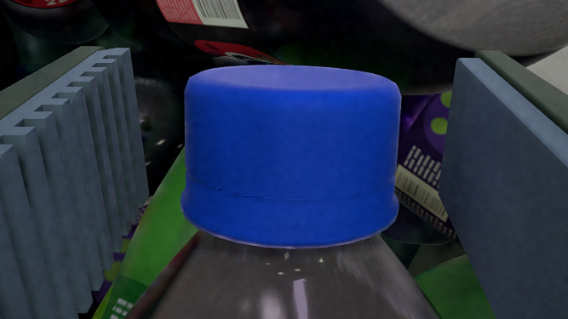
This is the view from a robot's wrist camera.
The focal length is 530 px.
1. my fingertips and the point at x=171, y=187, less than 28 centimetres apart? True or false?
True
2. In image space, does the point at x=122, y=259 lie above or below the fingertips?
Below
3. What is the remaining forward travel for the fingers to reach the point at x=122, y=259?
Roughly 5.4 inches
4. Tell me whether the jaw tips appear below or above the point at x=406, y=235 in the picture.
Above
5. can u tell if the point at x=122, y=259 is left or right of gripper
Left
